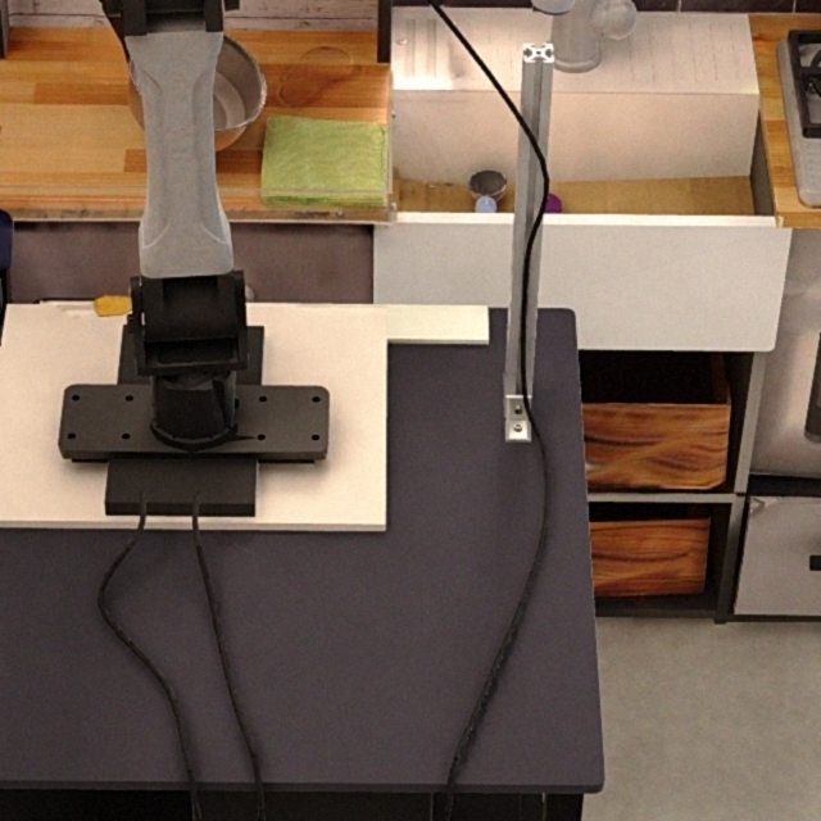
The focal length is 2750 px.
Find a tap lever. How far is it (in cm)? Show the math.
Position in the image: (616, 21)
Endpoints: (604, 18), (636, 20)
Apparent size = sqrt((636 - 604)**2 + (20 - 18)**2) = 32 px
Real size ~ 2.8 cm
Distance from the camera = focal length * real size / apparent size = 2750 * 2.8 / 32 = 240.6 cm
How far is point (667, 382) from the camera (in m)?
2.612
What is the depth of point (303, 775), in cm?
185.8
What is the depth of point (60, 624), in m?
1.949
